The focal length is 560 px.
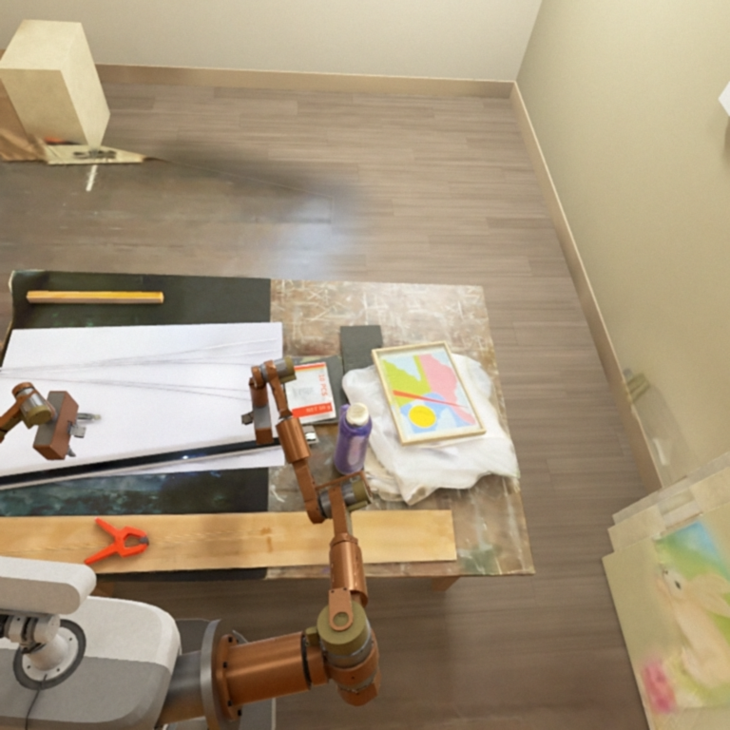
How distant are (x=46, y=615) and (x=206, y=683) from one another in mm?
247

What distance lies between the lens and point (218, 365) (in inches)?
69.56

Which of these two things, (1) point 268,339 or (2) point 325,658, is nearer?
(2) point 325,658

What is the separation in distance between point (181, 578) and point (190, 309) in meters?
0.861

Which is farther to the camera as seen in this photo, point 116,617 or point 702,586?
point 702,586

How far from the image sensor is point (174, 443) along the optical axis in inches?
63.65

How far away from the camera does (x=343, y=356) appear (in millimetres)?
1815

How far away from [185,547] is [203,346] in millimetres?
631

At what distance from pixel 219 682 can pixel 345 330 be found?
1214 millimetres

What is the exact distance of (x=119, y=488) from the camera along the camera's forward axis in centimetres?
153.7

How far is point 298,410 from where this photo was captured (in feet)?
5.552

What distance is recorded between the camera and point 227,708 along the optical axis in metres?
0.811

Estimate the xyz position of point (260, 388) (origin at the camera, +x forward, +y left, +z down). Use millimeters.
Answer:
(1332, 246, 55)

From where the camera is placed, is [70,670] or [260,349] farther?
[260,349]

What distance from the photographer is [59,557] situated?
1.425 meters

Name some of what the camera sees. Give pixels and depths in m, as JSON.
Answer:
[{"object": "long straightedge ruler", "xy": [37, 472], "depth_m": 1.522}, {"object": "black table mat", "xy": [217, 295], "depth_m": 1.917}, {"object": "orange spring clamp", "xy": [113, 550], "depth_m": 1.423}, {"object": "wooden batten", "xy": [54, 296], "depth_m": 1.825}, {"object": "dark grey book", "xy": [335, 382], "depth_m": 1.762}]

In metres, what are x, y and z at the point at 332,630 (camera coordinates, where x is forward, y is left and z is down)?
(0.823, 0.048, 0.388)

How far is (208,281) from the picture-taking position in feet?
6.379
